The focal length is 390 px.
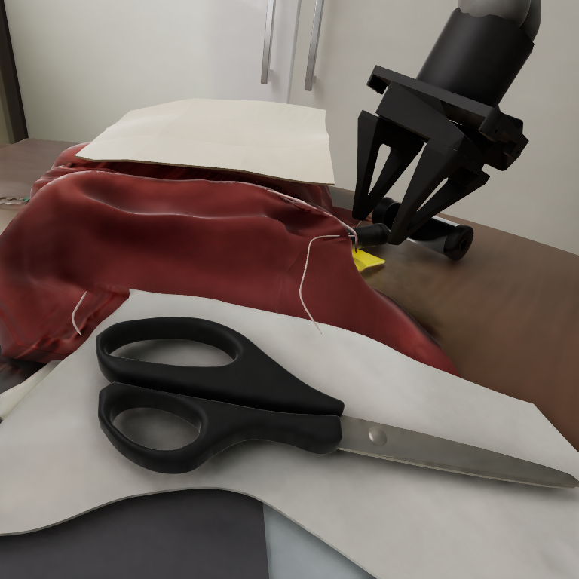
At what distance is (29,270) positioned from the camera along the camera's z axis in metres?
0.165

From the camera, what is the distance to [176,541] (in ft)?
0.321

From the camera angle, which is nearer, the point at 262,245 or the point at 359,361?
the point at 359,361

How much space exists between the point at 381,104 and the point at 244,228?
14.6cm

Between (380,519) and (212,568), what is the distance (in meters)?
0.045

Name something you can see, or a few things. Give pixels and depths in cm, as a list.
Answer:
- black handled scissors [259, 412]: 11.2 cm

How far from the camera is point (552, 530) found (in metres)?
0.109

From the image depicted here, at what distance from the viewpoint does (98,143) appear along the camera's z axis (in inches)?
10.39

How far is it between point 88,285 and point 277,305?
3.19 inches

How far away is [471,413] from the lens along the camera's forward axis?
0.478ft

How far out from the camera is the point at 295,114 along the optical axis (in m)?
0.360

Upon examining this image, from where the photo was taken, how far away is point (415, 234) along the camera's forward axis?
1.047 feet

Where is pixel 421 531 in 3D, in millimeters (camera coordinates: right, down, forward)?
(35, 65, 104)

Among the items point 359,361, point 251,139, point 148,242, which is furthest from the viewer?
point 251,139

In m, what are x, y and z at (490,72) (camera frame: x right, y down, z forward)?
(0.121, -0.131, 0.234)

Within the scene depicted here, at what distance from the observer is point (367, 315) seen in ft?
0.620

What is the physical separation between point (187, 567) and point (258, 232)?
14.2 centimetres

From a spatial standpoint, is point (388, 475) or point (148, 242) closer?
point (388, 475)
